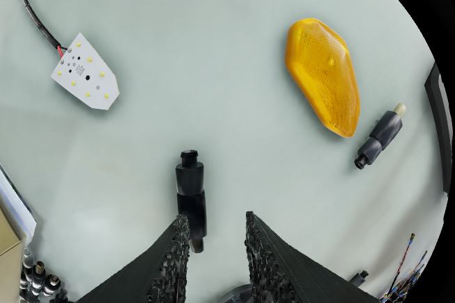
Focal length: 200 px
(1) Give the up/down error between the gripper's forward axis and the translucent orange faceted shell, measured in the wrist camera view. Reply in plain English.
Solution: The vertical component of the translucent orange faceted shell's offset from the gripper axis, in the wrist image, is 7.9 centimeters up.
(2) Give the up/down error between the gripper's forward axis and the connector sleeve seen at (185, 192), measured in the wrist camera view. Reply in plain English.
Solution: The vertical component of the connector sleeve seen at (185, 192)'s offset from the gripper axis, in the wrist image, is 1.0 centimeters up.
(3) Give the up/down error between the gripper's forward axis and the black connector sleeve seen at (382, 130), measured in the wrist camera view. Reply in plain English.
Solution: The vertical component of the black connector sleeve seen at (382, 130)'s offset from the gripper axis, in the wrist image, is 4.6 centimeters up.
